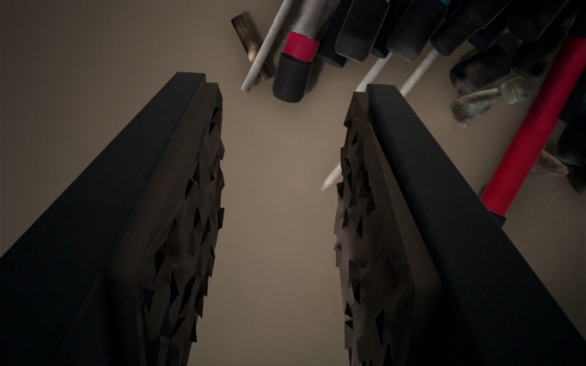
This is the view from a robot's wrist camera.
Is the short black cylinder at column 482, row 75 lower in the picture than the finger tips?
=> No
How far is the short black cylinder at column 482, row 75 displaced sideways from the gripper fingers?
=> 6.1 cm to the right
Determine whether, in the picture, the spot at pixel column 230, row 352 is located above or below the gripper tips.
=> Below
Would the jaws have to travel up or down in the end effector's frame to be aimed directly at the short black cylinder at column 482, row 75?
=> Down
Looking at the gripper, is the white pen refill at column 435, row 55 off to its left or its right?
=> Right
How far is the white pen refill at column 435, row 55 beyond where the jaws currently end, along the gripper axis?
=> 10.0 cm
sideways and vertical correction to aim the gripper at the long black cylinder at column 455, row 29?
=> 5.0 cm to the right / 0.2 cm up
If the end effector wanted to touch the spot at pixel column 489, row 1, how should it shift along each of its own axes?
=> 5.9 cm to the right / 1.0 cm up / 9.3 cm forward
